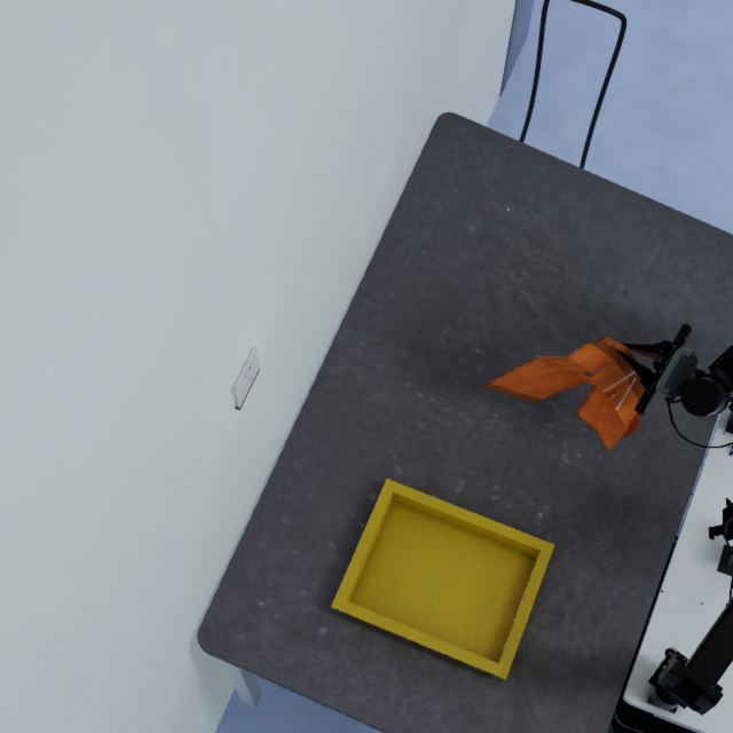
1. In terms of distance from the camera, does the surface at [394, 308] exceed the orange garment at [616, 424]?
yes
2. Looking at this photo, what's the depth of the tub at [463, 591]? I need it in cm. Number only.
239
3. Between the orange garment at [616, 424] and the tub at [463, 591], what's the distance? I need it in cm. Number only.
45
